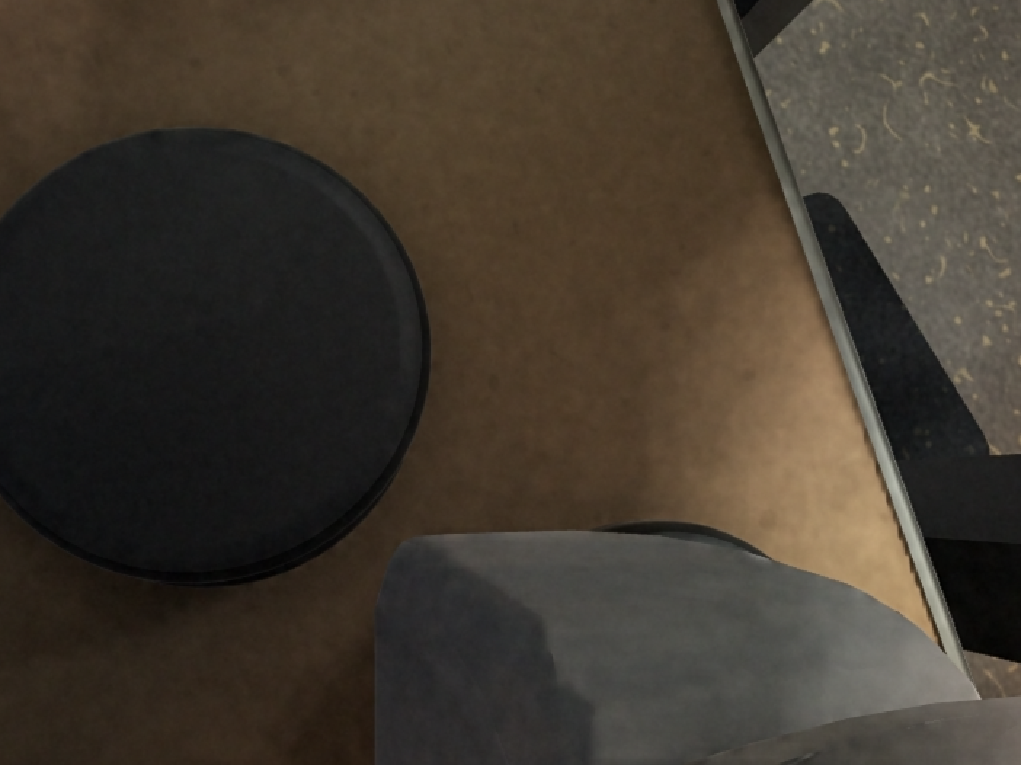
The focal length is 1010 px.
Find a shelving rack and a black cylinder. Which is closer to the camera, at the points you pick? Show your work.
Shelving rack: pixel (869, 402), depth ≈ 23.5 cm
Black cylinder: pixel (204, 370), depth ≈ 16.8 cm
Compare the depths: 16.8 < 23.5
Closer to the camera: black cylinder
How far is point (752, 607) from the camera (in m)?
0.104
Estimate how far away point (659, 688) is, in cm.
8.9
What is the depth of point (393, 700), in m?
0.133
